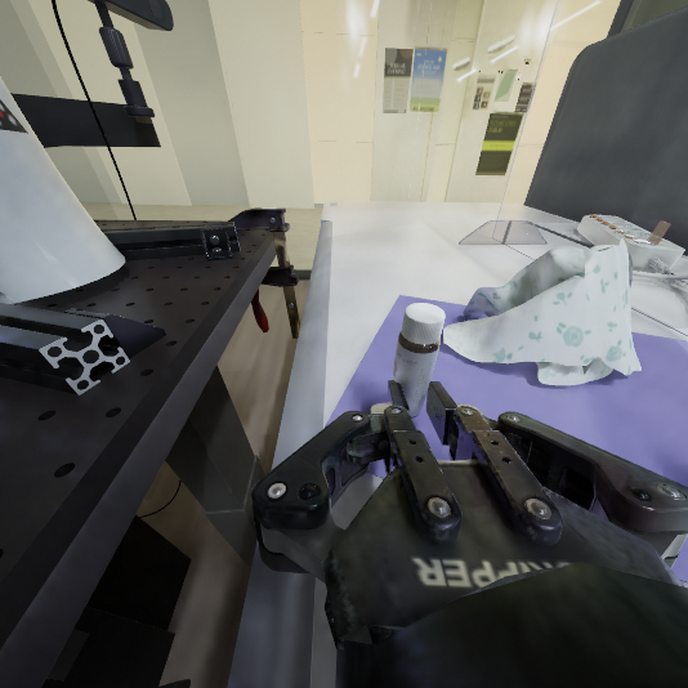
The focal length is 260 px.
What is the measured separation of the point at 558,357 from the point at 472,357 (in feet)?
0.211

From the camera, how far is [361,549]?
0.061m

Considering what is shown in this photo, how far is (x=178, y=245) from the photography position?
1.117 ft

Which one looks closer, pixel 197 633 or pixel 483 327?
pixel 483 327

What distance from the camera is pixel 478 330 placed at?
24.5 centimetres

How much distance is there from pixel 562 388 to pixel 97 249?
1.374 ft

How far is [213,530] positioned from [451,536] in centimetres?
95.0

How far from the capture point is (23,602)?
8.6 centimetres

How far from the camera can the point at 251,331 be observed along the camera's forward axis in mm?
1632

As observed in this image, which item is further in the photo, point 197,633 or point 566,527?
point 197,633

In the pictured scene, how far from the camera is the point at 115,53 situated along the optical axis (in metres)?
0.367

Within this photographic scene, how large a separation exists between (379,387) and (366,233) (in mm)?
514

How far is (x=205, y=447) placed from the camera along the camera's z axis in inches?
11.56

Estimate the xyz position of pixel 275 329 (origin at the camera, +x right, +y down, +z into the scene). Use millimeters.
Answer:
(-402, -76, 1651)

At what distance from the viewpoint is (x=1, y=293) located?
204mm

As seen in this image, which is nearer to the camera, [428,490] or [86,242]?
[428,490]

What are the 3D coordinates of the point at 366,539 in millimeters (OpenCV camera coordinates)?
(6, 50, 63)
